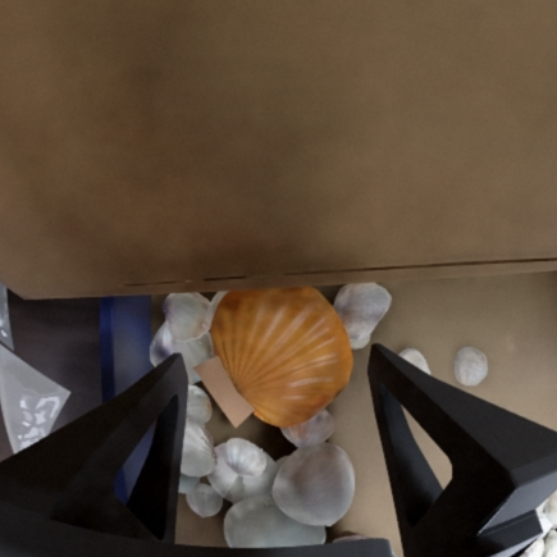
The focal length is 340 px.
Q1. Find the depth of the shiny plastic sheet at (x=31, y=416). Measure in centimeters. Leave out the unit.
A1. 13.0

Q2. What's the distance from my viewpoint to point (x=468, y=374), in centimeters? Leave out the unit.
A2. 14.1

Q3. Compute the depth of the small white seashell at (x=474, y=366) in camera coordinates. Measure in centimeters. Leave out the unit.
A3. 14.0

Q4. I need the actual distance from point (x=468, y=374) to the orange seashell at (x=281, y=382), not the on-screen one. Measure in centimeters. Leave out the unit.
A4. 9.2

Q5. how far away is the orange seashell at (x=281, y=382) from the camera in this shot
Measure in centimeters. Leave out the unit.
A5. 12.9

Q6. Please report the distance between the lens and point (x=49, y=475). Measure in centimeters. Leave out the unit.
A6. 4.2

Q7. Find the depth of point (x=374, y=307). Measure in centimeters. Leave out the unit.
A7. 13.7

